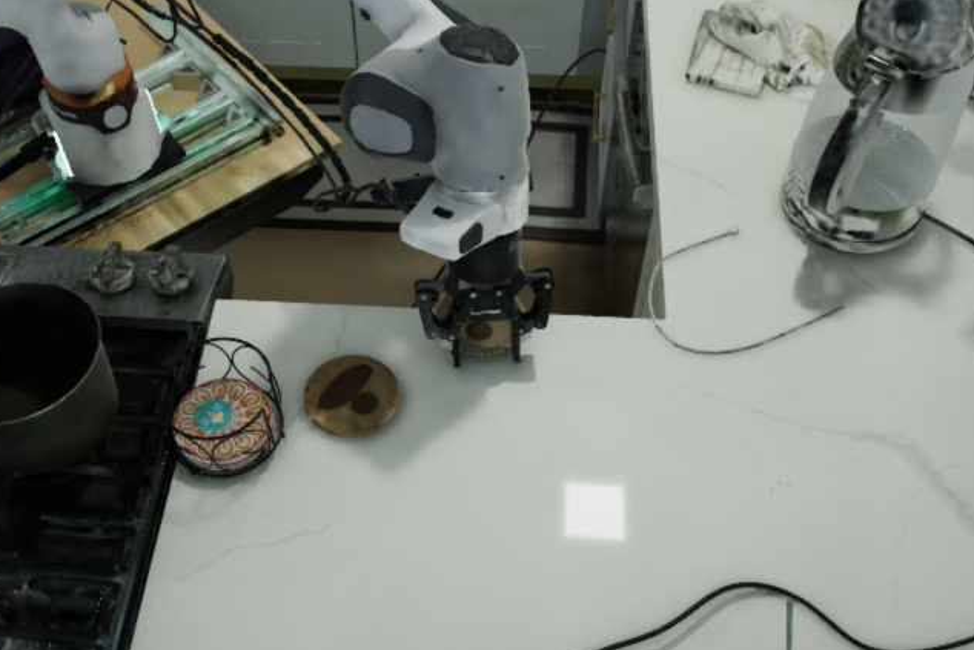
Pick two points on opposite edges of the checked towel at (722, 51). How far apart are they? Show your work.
Real span ~ 8.2 cm
Edge pixels: (694, 43), (755, 60)
Apparent span = sqrt((755 - 694)**2 + (60 - 43)**2) = 63 px
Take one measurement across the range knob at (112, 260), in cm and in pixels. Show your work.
Real span ~ 5.9 cm
Edge pixels: (112, 241), (112, 291)
Apparent span = 291 - 241 = 50 px
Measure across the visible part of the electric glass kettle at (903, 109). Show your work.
Real span ~ 14.4 cm
Edge pixels: (823, 76), (956, 132)
Apparent span = sqrt((956 - 823)**2 + (132 - 76)**2) = 144 px
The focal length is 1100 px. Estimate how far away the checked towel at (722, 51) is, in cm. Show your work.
Distance from the camera = focal length * real span / apparent span = 1100 * 8.2 / 63 = 143.2 cm
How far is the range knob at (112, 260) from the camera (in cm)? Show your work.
Distance from the camera = focal length * real span / apparent span = 1100 * 5.9 / 50 = 129.8 cm
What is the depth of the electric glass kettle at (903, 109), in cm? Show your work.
Distance from the camera = focal length * real span / apparent span = 1100 * 14.4 / 144 = 110.0 cm
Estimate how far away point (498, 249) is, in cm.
104.9
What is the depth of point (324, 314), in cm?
122.9
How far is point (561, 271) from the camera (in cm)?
244.2
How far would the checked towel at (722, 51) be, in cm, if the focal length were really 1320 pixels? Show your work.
Distance from the camera = focal length * real span / apparent span = 1320 * 8.2 / 63 = 171.8 cm
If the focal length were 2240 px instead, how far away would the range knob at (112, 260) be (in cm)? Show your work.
Distance from the camera = focal length * real span / apparent span = 2240 * 5.9 / 50 = 264.3 cm
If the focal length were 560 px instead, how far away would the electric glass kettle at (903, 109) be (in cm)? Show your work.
Distance from the camera = focal length * real span / apparent span = 560 * 14.4 / 144 = 56.0 cm
